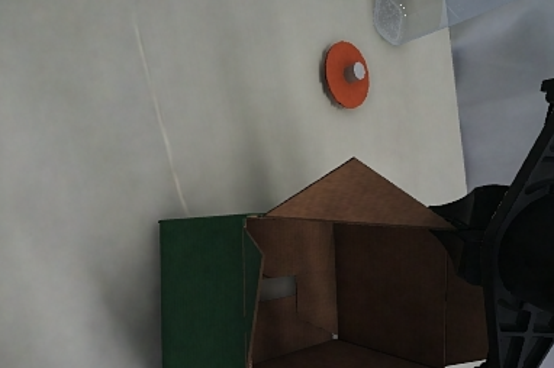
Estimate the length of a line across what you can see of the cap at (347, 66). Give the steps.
Physical size ≈ 7.3 cm
Endpoints: (347, 42), (347, 108)
Apparent size = 108 - 42 = 66 px
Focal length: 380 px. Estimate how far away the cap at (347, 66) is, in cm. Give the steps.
Depth = focal length × physical size / apparent size = 380 × 7.3 / 66 = 42.0 cm
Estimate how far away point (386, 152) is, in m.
0.48
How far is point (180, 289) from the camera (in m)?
0.28
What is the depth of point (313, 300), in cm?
40.7
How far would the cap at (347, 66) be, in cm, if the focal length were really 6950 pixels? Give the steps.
Depth = focal length × physical size / apparent size = 6950 × 7.3 / 66 = 768.7 cm
